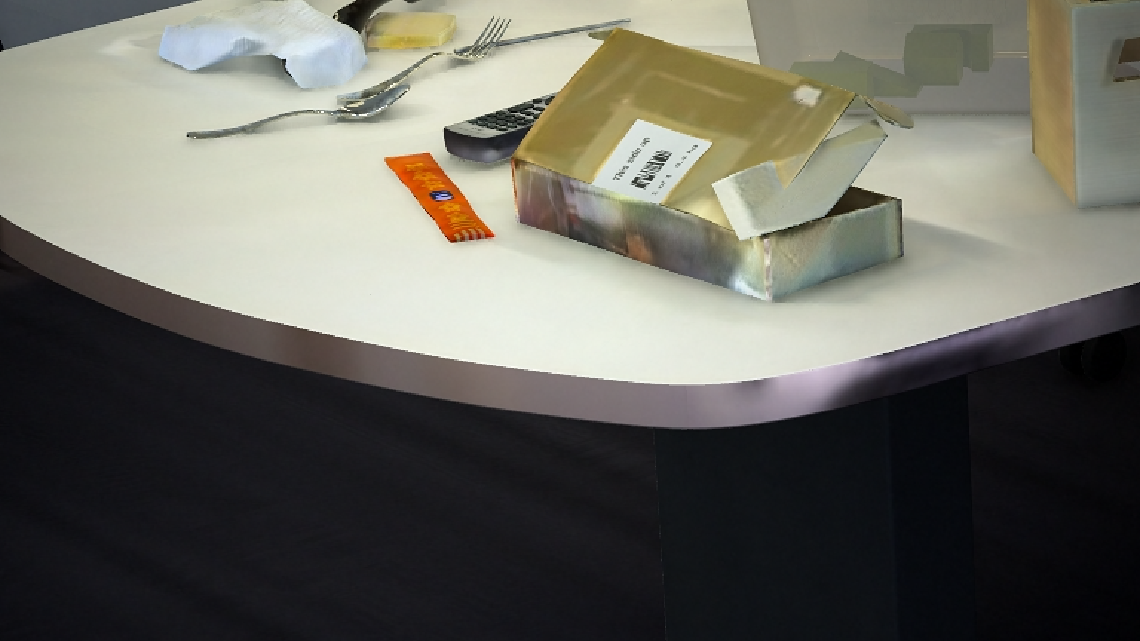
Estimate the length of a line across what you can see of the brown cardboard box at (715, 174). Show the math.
Physical size ≈ 15.2 cm
Opposite edges: (685, 275), (750, 62)
Apparent size = √((750 − 685)² + (275 − 62)²) = 223 px
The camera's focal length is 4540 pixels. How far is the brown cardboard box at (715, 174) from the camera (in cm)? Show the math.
Distance = focal length × physical size / apparent size = 4540 × 15.2 / 223 = 309.5 cm
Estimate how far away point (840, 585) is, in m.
3.42
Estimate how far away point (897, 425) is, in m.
3.33
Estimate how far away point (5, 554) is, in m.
4.64
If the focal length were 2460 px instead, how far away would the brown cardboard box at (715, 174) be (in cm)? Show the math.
Distance = focal length × physical size / apparent size = 2460 × 15.2 / 223 = 167.7 cm
